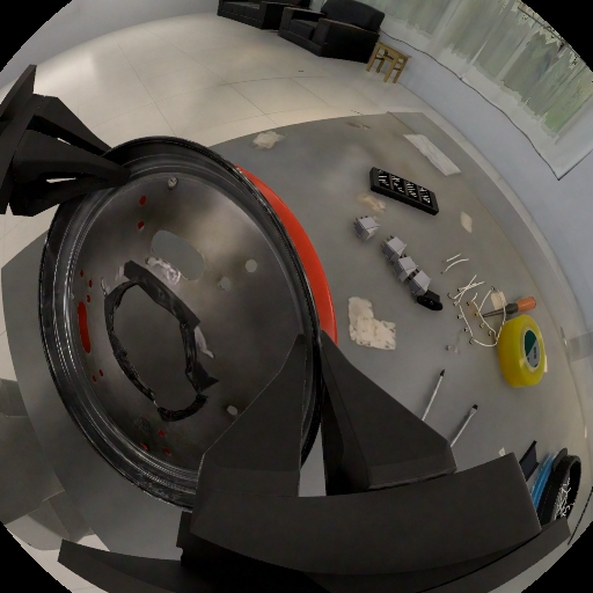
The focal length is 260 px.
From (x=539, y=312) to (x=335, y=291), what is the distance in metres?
0.580

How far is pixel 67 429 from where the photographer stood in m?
0.189

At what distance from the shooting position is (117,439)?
161mm

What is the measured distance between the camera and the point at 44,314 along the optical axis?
0.145 meters

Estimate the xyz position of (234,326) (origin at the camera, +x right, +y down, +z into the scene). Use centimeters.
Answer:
(-3.2, 1.5, 13.1)

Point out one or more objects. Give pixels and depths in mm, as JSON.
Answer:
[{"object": "black plug connector", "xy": [427, 302], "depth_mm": 353}, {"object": "yellow tape roll", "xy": [512, 348], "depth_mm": 327}, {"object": "black screwdriver bit case", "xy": [423, 196], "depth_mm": 429}]

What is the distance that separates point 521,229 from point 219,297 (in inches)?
34.57

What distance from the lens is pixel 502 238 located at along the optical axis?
0.493 metres

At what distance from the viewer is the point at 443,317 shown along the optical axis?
1.162ft

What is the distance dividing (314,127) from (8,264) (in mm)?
637

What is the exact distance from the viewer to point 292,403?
0.199 ft

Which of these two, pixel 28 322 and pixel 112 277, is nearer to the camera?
pixel 112 277

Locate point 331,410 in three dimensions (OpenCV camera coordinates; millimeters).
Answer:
(14, 44, 92)

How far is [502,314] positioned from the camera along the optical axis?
1.299 ft

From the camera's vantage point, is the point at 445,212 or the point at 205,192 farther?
the point at 445,212

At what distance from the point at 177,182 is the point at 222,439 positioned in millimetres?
141

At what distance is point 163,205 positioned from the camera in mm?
134

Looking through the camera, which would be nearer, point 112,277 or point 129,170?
point 129,170
